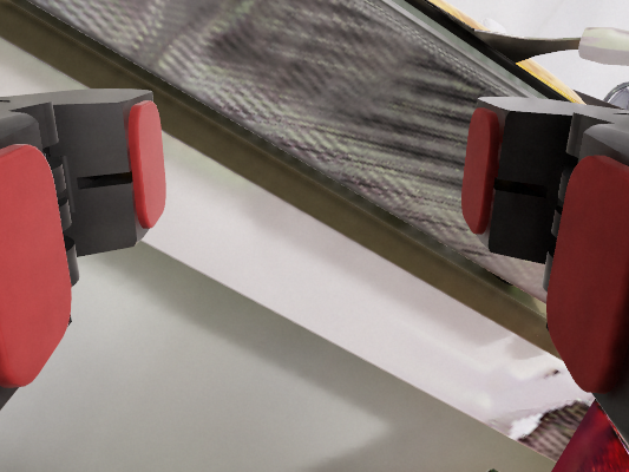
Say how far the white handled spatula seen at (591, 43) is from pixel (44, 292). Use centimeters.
25.4cm

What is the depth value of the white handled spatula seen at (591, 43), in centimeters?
23.7cm

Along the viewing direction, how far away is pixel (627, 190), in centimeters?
6.6cm

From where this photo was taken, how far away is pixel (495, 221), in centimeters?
13.4cm

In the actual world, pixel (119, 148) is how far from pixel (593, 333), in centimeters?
11.1cm

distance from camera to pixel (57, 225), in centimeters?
8.9cm

